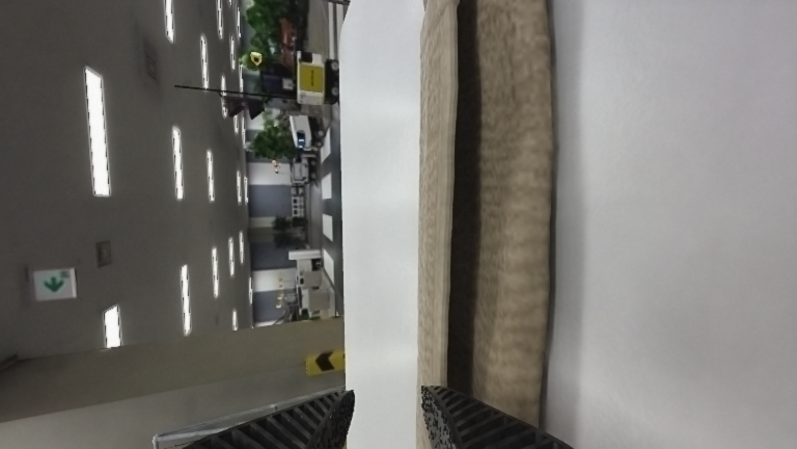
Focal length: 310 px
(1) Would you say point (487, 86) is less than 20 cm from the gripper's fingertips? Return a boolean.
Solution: True
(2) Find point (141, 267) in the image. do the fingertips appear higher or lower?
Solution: Lower
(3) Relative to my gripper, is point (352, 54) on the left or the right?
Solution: left
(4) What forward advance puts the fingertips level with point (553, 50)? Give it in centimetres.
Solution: 1.0
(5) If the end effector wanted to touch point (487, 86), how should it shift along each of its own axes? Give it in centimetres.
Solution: 3.8 to the right, 10.9 up, 2.2 forward
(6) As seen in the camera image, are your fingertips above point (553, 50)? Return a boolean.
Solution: False
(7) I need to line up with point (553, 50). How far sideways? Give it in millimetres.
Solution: 57 to the right
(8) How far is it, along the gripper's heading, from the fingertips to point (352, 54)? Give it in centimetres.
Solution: 31.3
